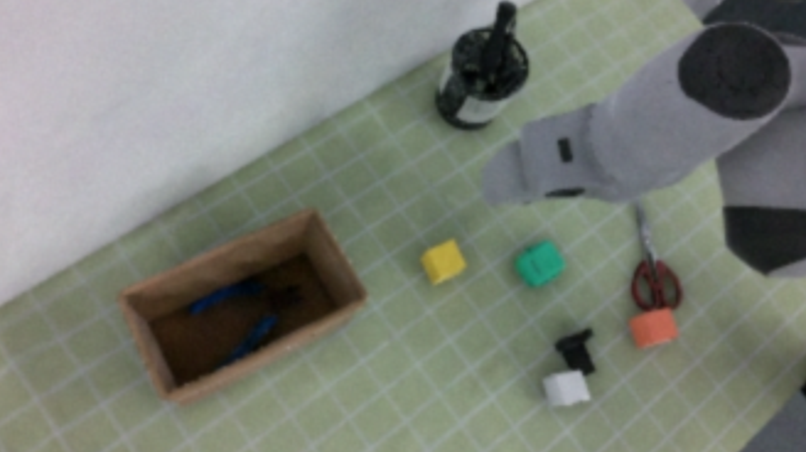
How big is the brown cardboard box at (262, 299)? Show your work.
Physical size ≈ 19.5 cm
Edges: (140, 353), (348, 262)
Size in pixels = √((348 − 140)² + (353 − 262)²) = 227 px
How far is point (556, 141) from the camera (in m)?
0.58
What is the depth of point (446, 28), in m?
0.82
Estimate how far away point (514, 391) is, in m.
0.77
